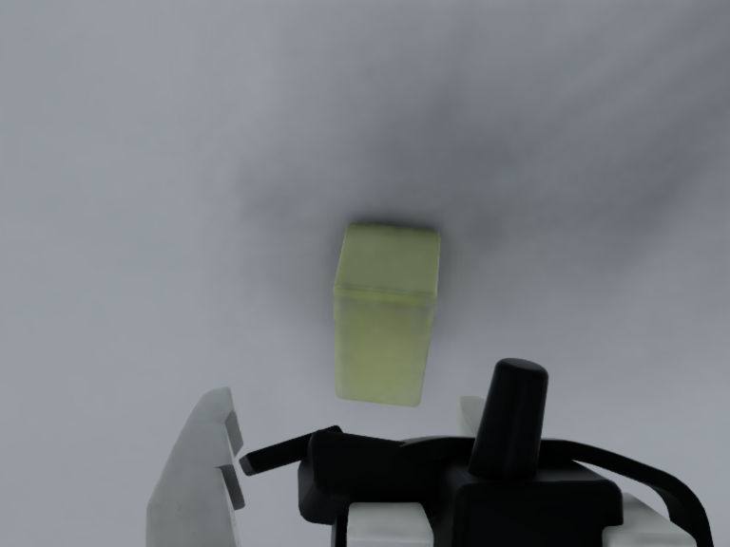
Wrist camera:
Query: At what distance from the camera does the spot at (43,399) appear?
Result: 0.216 meters
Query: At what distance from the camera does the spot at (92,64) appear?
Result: 0.119 meters
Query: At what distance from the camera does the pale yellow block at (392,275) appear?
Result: 0.128 meters
